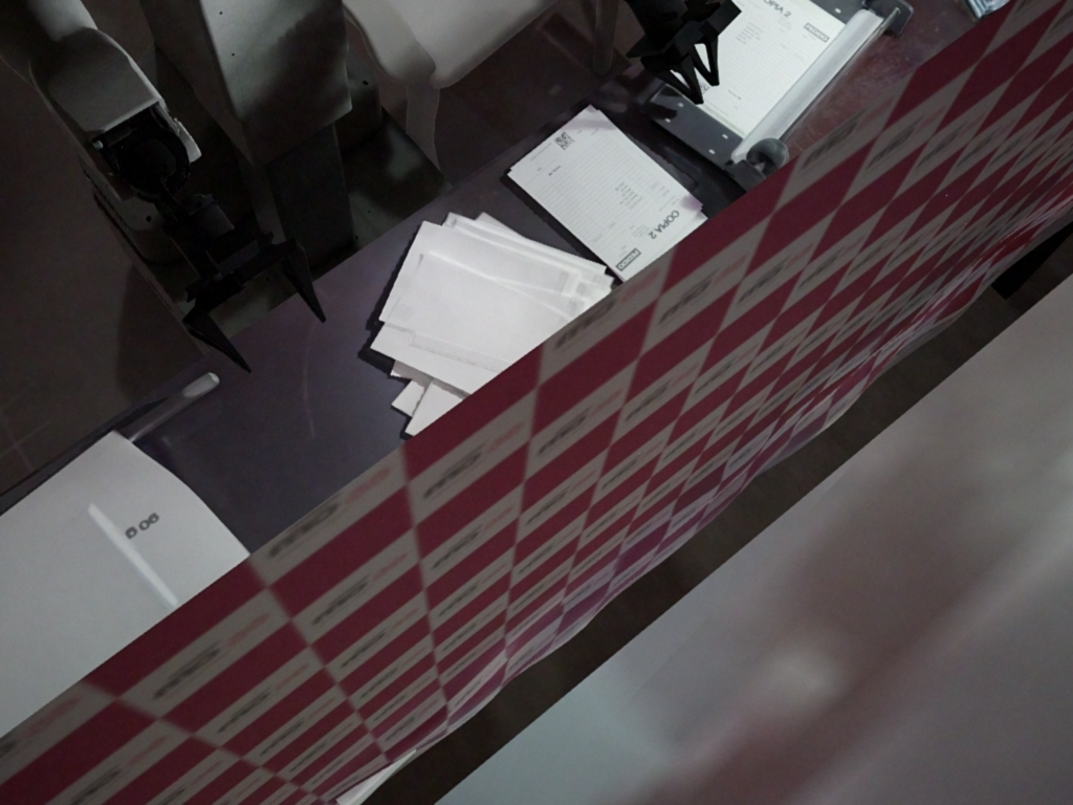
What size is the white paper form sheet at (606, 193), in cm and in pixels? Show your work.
Real size: about 19.7 cm
Edges: (548, 140), (664, 245)
Size in the image = sqrt((664 - 548)^2 + (245 - 140)^2) = 156 px
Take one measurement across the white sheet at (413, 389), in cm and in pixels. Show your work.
Real size: about 5.2 cm
Edges: (402, 410), (423, 372)
Size in the image = sqrt((423 - 402)^2 + (410 - 372)^2) = 43 px
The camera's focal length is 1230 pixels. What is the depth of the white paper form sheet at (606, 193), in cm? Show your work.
Depth = focal length * real size / size in the image = 1230 * 19.7 / 156 = 155.3 cm
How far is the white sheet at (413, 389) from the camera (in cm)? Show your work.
Depth = focal length * real size / size in the image = 1230 * 5.2 / 43 = 148.7 cm
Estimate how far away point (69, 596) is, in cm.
126.6
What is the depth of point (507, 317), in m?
1.427
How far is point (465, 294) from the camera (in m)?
1.437
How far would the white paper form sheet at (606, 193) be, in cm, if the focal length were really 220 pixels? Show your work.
Depth = focal length * real size / size in the image = 220 * 19.7 / 156 = 27.8 cm
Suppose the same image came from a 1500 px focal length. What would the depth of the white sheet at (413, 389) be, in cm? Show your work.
Depth = focal length * real size / size in the image = 1500 * 5.2 / 43 = 181.4 cm
